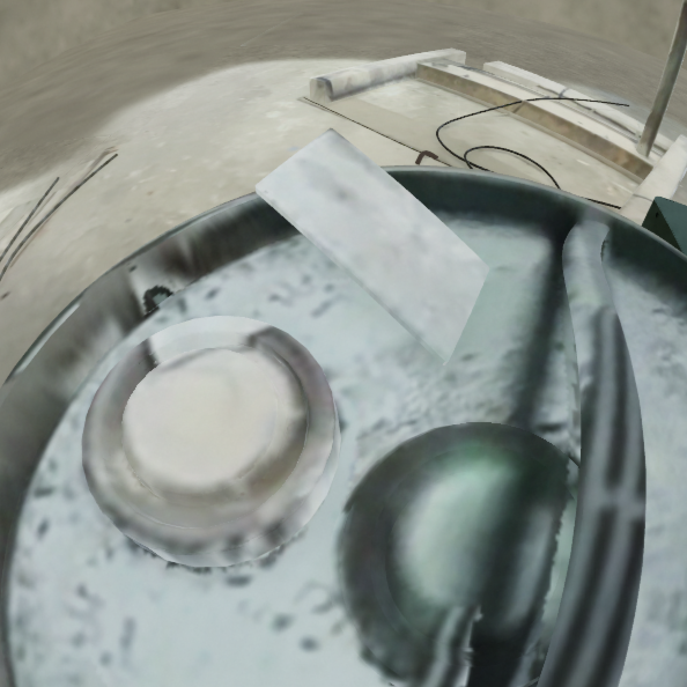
Prompt: Which sits in front relative to the camera, the grey flat plate at (363,244) or the spot at pixel (178,603)?
Response: the spot at pixel (178,603)

Prompt: Would you say the spot at pixel (255,577) or the spot at pixel (286,228) is farther from the camera?
Response: the spot at pixel (286,228)

Prompt: Say the depth of the spot at pixel (431,607).
Response: approx. 8.7 centimetres

Prompt: what is distance between the spot at pixel (13,531) and the grey flat plate at (363,244)
Response: approx. 14.2 centimetres

Prompt: How far from the camera would you say the spot at pixel (13,531) is?
Response: approx. 9.0 centimetres

Prompt: Next, the distance between the spot at pixel (255,577) and the spot at pixel (34,456).
Response: approx. 7.8 centimetres

Prompt: From the camera, how far is the spot at pixel (34,456)?
Response: approx. 10.5 centimetres

Prompt: what depth is the spot at pixel (571,504) at
Response: approx. 9.4 centimetres

